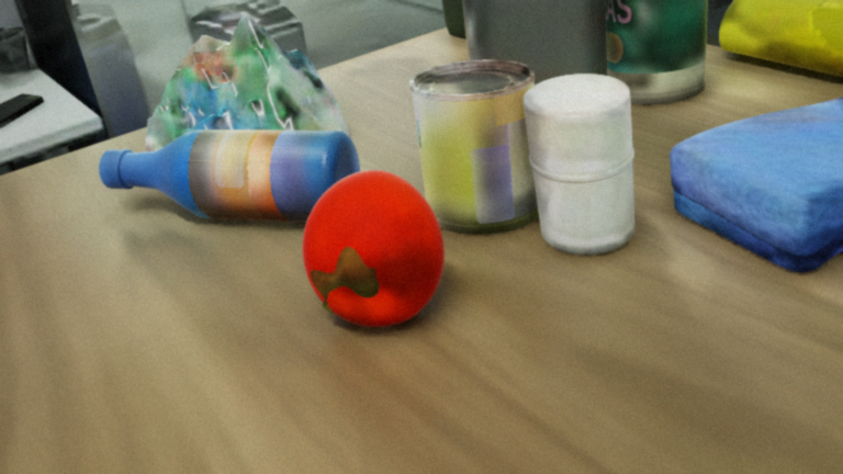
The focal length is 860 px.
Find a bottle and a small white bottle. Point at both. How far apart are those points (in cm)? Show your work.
Bottle: at (233, 166), depth ≈ 34.4 cm
Small white bottle: at (580, 138), depth ≈ 28.1 cm
Offset across the image ≈ 12.6 cm
Depth offset = 34.4 − 28.1 = 6.3 cm
Distance = √(offset across the image² + depth offset²) = √(12.6² + 6.3²) = 14.1 cm
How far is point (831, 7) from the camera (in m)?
0.41
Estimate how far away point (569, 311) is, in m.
0.28
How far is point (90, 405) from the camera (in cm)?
26.6
